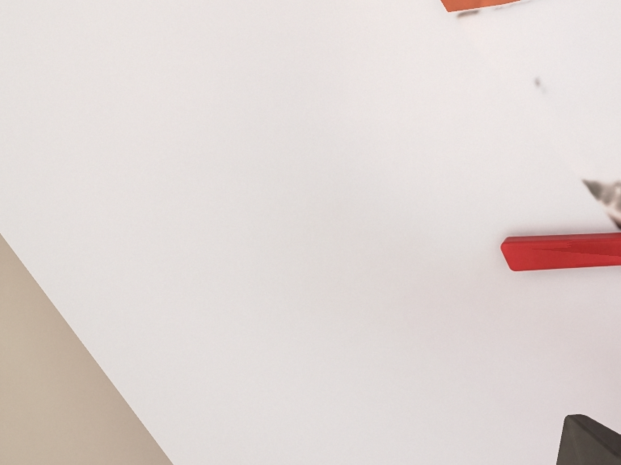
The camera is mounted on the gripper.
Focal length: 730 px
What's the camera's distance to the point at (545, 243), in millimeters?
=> Approximately 318 millimeters
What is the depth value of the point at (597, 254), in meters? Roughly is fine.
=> Approximately 0.31 meters
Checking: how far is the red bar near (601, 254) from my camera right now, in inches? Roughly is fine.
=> Approximately 12 inches
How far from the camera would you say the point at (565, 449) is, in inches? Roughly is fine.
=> Approximately 4 inches
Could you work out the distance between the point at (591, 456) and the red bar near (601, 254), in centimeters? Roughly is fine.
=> Approximately 22 centimeters
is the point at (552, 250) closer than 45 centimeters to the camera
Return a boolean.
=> True
